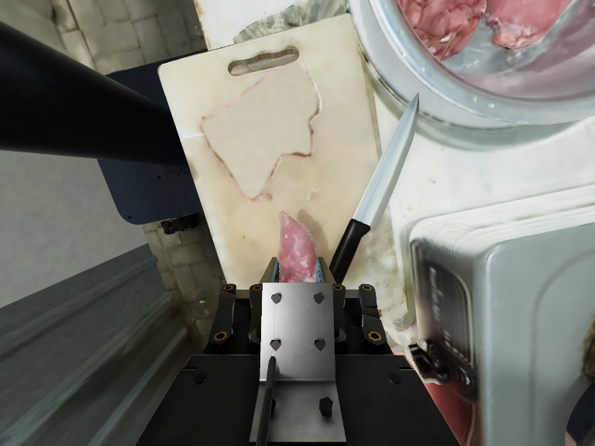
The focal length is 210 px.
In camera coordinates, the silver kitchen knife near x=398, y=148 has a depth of 238 mm.
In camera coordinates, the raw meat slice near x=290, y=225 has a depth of 193 mm.
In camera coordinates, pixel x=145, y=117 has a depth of 430 mm.
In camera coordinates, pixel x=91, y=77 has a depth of 330 mm.
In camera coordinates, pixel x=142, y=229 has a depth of 1037 mm.
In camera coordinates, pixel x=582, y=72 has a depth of 197 mm.
